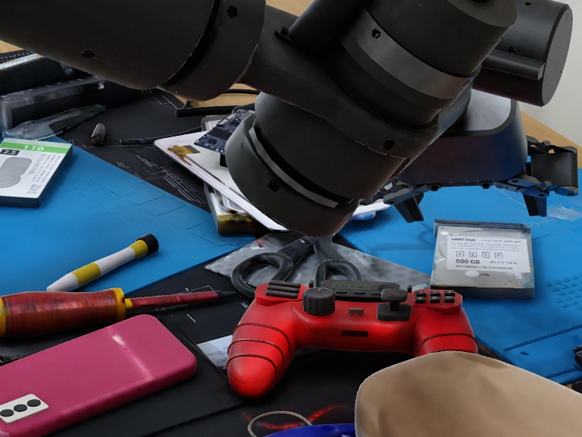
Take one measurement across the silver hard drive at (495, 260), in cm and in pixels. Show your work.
Real size ~ 7.1 cm
Edges: (434, 258), (532, 262)
Size in pixels = sqrt((532 - 434)**2 + (262 - 258)**2) = 98 px
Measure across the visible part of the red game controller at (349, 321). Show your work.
Real size ~ 15.9 cm
Edges: (228, 346), (462, 299)
Size in pixels = sqrt((462 - 228)**2 + (346 - 299)**2) = 239 px
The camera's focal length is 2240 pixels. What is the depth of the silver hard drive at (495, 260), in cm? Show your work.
Depth = focal length * real size / size in pixels = 2240 * 7.1 / 98 = 162.3 cm
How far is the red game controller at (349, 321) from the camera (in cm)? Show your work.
Depth = focal length * real size / size in pixels = 2240 * 15.9 / 239 = 149.0 cm
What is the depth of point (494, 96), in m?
1.409
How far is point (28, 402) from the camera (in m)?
1.428
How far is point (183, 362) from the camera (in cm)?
148.3
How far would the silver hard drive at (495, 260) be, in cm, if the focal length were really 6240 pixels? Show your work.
Depth = focal length * real size / size in pixels = 6240 * 7.1 / 98 = 452.1 cm
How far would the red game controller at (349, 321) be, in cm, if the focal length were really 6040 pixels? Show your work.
Depth = focal length * real size / size in pixels = 6040 * 15.9 / 239 = 401.8 cm
